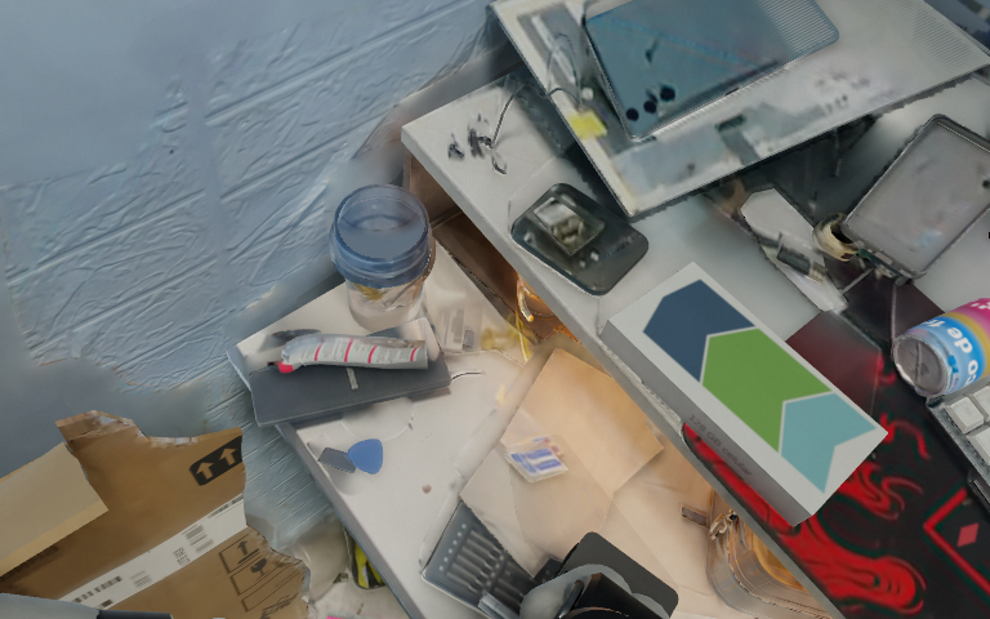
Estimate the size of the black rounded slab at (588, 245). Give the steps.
Actual span ≈ 8.6 cm
Edges: (531, 205), (628, 273)
Span in the image = sqrt((628 - 531)^2 + (273 - 205)^2) = 118 px
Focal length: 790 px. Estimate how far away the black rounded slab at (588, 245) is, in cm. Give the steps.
Depth = focal length * actual span / span in the image = 790 * 8.6 / 118 = 57.6 cm
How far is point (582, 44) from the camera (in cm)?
62.4
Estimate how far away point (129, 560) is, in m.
0.73
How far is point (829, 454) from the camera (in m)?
0.48
